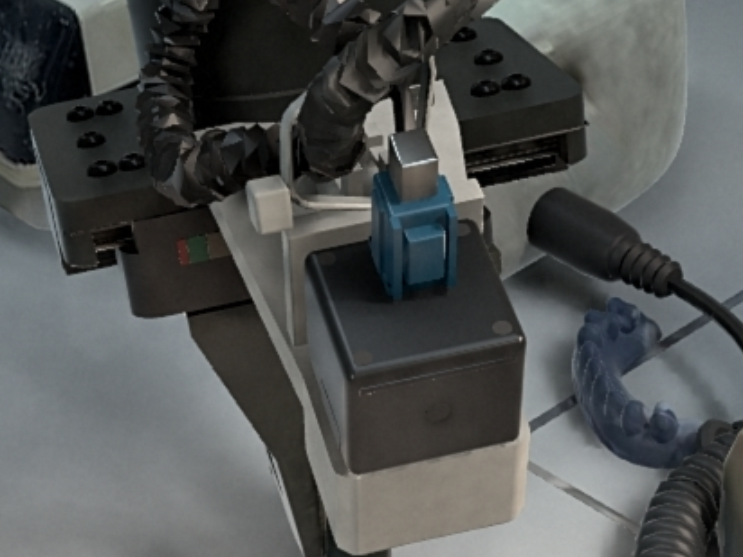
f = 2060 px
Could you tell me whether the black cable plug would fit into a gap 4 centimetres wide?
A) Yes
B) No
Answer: A)
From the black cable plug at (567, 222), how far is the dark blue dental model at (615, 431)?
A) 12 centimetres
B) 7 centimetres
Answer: B)
